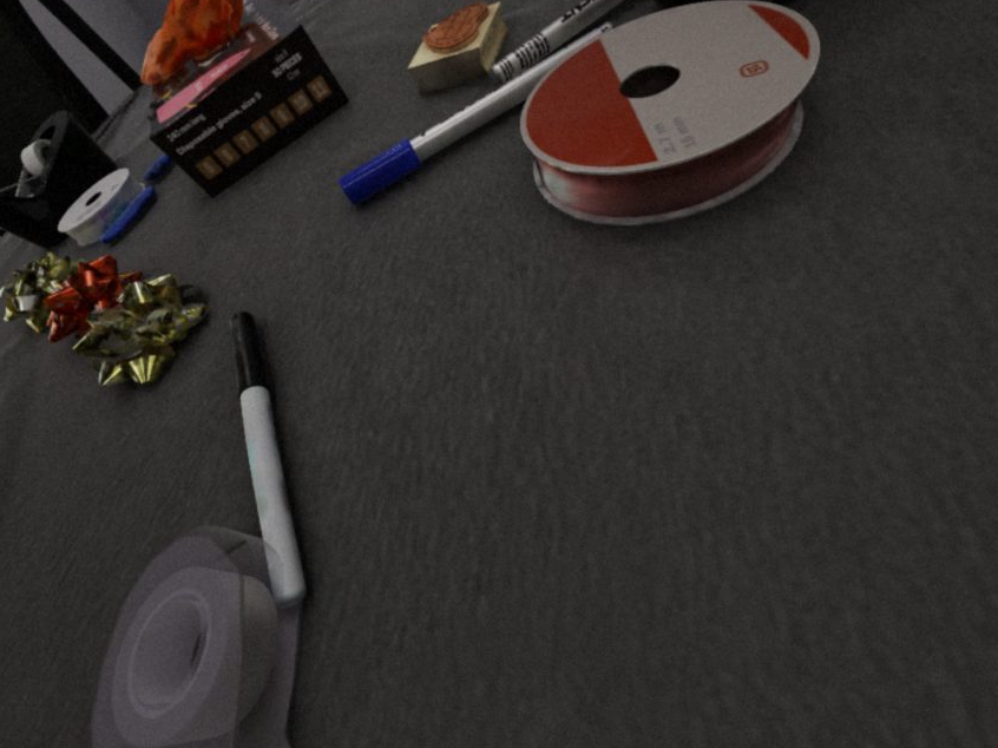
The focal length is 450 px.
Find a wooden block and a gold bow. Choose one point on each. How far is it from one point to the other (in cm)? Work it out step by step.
Wooden block: pixel (473, 31), depth ≈ 26.5 cm
Gold bow: pixel (159, 323), depth ≈ 23.4 cm
Difference across the image ≈ 24.0 cm
Depth difference = 26.5 − 23.4 = 3.1 cm
Straight-line distance = √(difference across the image² + depth difference²) = √(24.0² + 3.1²) = 24.2 cm
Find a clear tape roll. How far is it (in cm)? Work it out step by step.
Location: (201, 640)
Edges: (92, 710), (290, 706)
Apparent span = √((290 − 92)² + (710 − 706)²) = 198 px
True span ≈ 5.4 cm
Depth = focal length × true span / apparent span = 450 × 5.4 / 198 = 12.3 cm
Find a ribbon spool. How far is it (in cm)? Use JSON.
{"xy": [703, 137], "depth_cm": 14.1}
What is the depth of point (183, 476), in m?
0.191
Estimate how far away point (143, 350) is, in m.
0.253
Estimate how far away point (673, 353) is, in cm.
13.5
